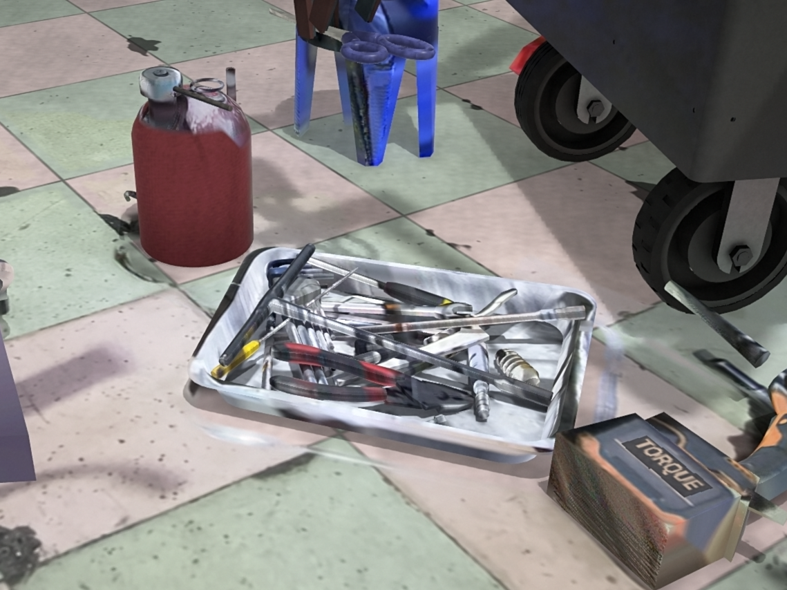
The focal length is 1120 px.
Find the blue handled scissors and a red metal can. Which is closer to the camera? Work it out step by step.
Blue handled scissors: pixel (354, 49), depth ~ 100.8 cm
Red metal can: pixel (211, 204), depth ~ 114.7 cm
Comparison: 100.8 < 114.7
Closer: blue handled scissors
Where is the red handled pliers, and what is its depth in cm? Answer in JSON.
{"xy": [410, 388], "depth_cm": 97.3}
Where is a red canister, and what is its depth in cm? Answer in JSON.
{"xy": [150, 78], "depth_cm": 108.4}
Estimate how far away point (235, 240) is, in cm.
118.9
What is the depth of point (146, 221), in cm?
117.7
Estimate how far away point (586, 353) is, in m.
1.007
